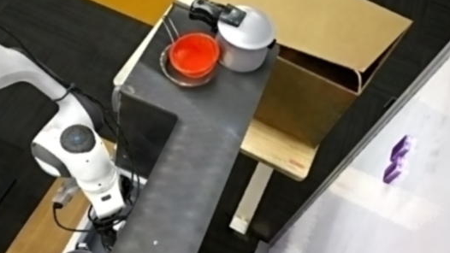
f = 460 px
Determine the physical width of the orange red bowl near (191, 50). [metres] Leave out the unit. 0.107
